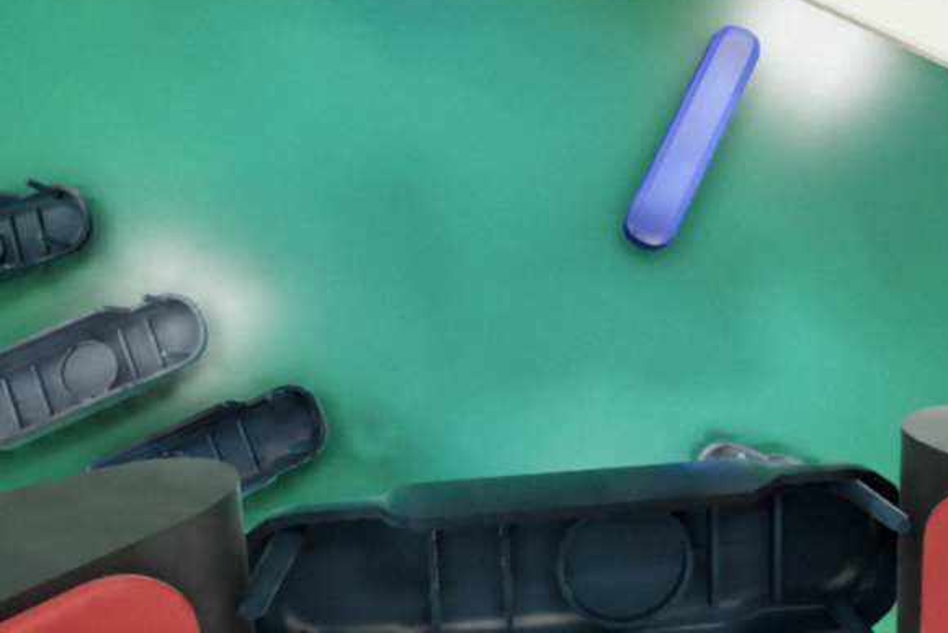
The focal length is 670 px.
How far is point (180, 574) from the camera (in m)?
0.066
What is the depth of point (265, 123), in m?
0.232
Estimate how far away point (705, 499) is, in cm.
8.0
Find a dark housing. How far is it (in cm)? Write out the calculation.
Location: (58, 378)
Opposite edges: (73, 317), (112, 405)
Span in the image = sqrt((112 - 73)**2 + (405 - 317)**2) = 96 px
Real span ~ 2.9 cm
Depth = focal length * real span / span in the image = 670 * 2.9 / 96 = 20.2 cm
